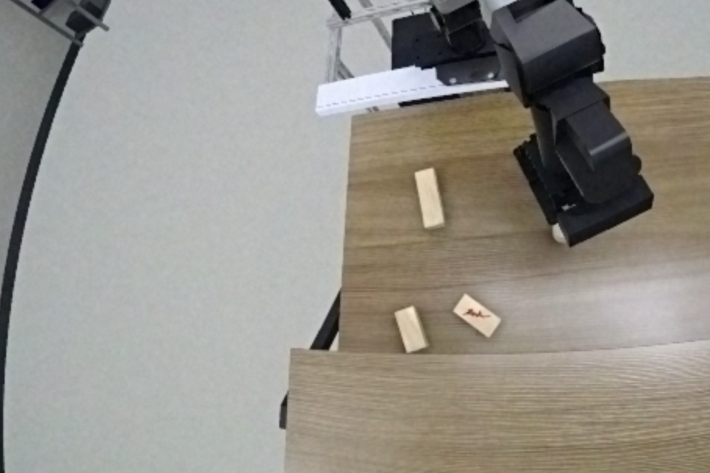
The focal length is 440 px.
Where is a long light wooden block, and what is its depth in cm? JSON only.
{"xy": [429, 186], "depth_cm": 65.7}
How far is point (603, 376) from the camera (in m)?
0.387
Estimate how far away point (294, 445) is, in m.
0.500
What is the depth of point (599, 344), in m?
0.509
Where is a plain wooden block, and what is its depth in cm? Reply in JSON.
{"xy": [412, 330], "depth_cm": 60.6}
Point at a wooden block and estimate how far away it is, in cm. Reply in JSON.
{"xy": [486, 322], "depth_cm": 56.7}
